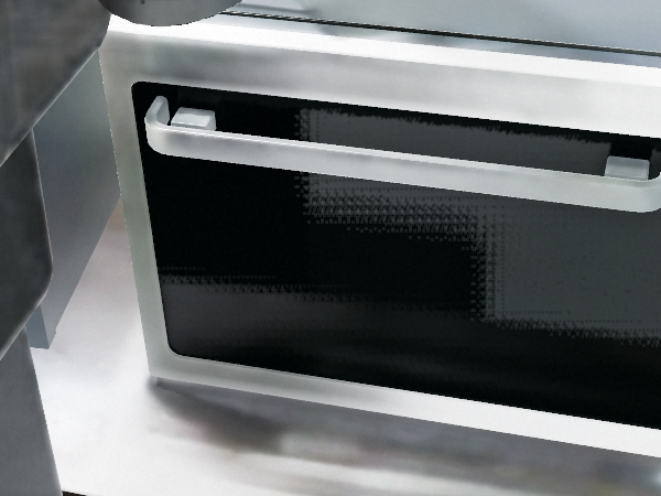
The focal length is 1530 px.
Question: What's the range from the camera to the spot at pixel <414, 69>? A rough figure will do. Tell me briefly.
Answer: 104 cm or so.

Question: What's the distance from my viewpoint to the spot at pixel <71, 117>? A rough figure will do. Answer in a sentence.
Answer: The depth is 134 cm.

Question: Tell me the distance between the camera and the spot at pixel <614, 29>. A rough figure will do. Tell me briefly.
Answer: 106 cm, roughly.

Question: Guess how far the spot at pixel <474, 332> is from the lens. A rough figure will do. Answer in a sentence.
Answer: I'd estimate 118 cm.

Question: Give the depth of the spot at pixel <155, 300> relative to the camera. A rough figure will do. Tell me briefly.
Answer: Estimated at 124 cm.

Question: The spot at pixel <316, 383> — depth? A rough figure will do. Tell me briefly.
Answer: Approximately 125 cm.

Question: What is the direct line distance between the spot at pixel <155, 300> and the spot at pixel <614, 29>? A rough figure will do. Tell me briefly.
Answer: ~43 cm

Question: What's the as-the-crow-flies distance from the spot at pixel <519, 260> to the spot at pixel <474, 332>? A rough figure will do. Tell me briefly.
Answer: roughly 8 cm

